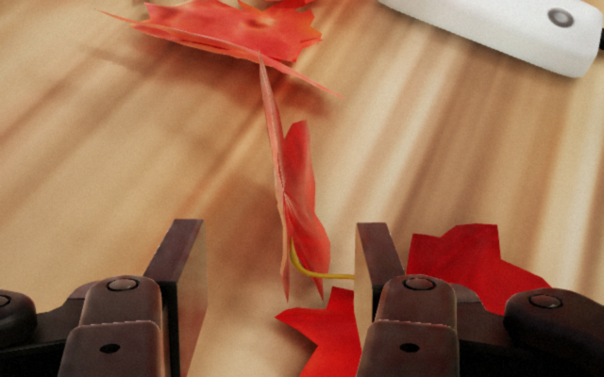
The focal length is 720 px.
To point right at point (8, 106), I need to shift 14.8 centimetres left and 0.2 centimetres up.
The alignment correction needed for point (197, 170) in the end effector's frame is 4.9 centimetres left and 2.9 centimetres down.
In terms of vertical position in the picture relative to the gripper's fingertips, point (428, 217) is further up.
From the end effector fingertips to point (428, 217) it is 23.0 centimetres.
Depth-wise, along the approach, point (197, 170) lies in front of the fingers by 20.9 centimetres.
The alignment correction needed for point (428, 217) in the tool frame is 7.2 centimetres right and 5.5 centimetres down.
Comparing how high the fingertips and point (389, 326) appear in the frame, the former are higher.
